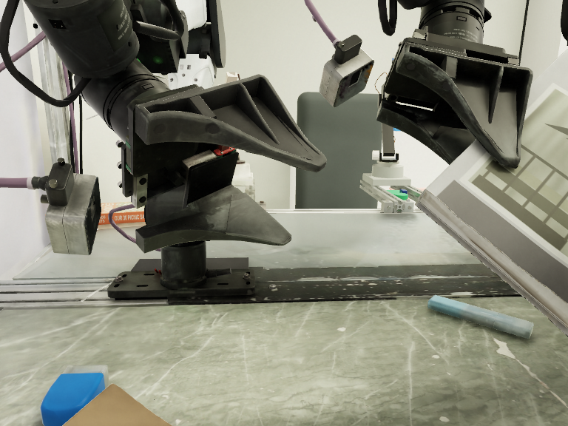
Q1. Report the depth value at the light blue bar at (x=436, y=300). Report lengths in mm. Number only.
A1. 538

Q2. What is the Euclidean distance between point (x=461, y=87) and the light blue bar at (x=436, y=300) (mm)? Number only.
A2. 306

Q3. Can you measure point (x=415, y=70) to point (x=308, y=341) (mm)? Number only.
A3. 302

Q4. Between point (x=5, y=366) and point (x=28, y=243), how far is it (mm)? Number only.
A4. 372

